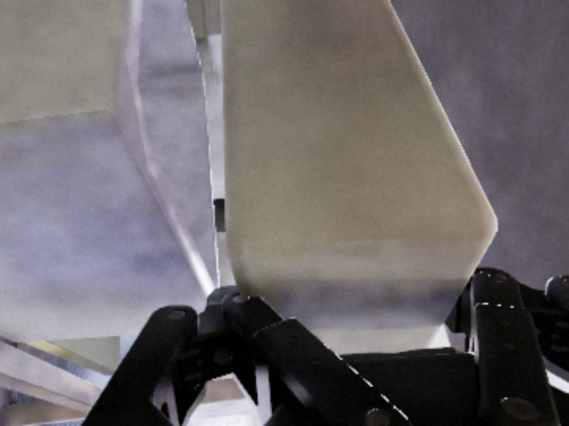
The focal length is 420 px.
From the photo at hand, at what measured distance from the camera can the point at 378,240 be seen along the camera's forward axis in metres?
0.104

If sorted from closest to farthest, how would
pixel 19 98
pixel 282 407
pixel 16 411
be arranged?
pixel 282 407
pixel 19 98
pixel 16 411

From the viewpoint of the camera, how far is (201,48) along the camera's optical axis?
615 mm

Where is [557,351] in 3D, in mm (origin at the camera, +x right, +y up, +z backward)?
(76, -39, -123)

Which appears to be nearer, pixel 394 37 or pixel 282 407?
pixel 282 407

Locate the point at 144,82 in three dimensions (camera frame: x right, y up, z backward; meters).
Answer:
(-0.201, 0.187, -0.584)

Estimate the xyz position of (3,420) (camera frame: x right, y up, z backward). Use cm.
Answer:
(-45.4, -33.7, -64.2)

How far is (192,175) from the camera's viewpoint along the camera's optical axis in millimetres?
518

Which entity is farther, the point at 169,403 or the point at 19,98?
the point at 19,98

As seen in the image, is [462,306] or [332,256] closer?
[332,256]

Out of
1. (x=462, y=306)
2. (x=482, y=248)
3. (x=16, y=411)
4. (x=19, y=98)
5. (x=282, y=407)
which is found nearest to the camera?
(x=282, y=407)

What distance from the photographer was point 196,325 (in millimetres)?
114

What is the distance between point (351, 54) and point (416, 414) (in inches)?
4.40

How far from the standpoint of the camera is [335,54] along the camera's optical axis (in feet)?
0.477

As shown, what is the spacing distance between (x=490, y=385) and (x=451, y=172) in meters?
0.053

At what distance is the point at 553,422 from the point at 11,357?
0.482 meters

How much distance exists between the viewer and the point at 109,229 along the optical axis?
0.270m

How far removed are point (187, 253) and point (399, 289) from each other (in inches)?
8.75

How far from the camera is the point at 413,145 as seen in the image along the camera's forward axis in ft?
0.386

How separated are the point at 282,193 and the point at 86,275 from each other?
0.855 feet

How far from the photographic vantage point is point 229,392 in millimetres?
668

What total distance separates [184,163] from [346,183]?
17.42 inches

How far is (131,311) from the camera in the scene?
384 mm
